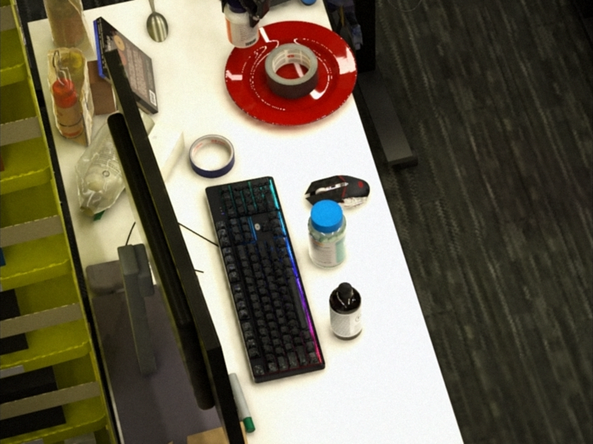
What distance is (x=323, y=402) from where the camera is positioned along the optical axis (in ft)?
13.821

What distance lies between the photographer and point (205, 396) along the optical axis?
3976 millimetres

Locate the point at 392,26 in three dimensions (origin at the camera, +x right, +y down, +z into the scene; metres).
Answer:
(0.230, -0.469, 5.630)

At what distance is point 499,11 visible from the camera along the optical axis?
18.516 feet

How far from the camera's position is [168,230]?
3.820 meters

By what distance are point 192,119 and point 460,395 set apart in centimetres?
92.5

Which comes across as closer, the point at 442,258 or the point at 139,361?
the point at 139,361

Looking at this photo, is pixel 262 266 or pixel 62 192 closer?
pixel 262 266

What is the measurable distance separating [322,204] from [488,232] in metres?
1.063

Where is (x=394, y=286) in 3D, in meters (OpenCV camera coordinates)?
(0.181, 0.120, 4.345)

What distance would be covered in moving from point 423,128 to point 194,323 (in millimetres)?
1768

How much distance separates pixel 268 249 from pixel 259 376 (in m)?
0.273

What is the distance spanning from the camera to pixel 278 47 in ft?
15.124

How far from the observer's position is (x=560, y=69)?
18.165 feet

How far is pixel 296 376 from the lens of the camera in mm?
4245

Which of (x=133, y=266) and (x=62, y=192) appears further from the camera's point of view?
(x=62, y=192)

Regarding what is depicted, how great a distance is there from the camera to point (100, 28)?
452.6 centimetres

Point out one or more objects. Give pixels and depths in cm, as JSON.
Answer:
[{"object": "black monitor", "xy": [167, 395], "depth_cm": 422.1}, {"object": "black lit keyboard", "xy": [280, 287], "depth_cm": 431.8}, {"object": "white bottle", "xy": [239, 35], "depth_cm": 455.1}]
